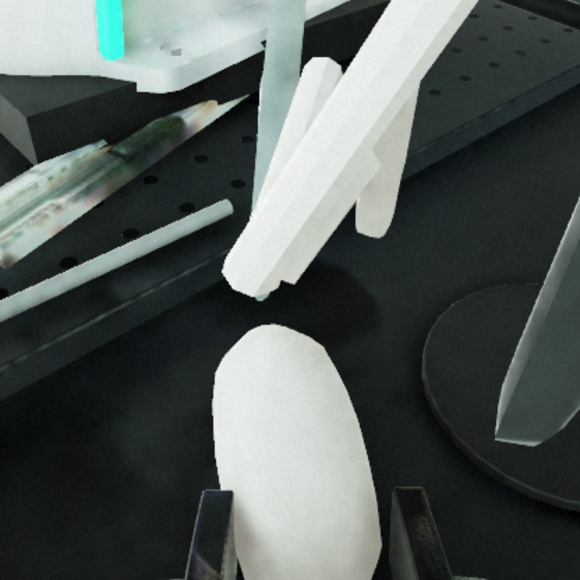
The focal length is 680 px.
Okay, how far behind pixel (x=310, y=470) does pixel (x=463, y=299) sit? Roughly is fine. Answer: 4 in
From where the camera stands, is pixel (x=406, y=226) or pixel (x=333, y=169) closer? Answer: Pixel (x=333, y=169)
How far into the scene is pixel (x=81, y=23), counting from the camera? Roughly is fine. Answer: 10 in
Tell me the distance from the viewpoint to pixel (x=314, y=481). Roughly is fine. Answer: 6 in
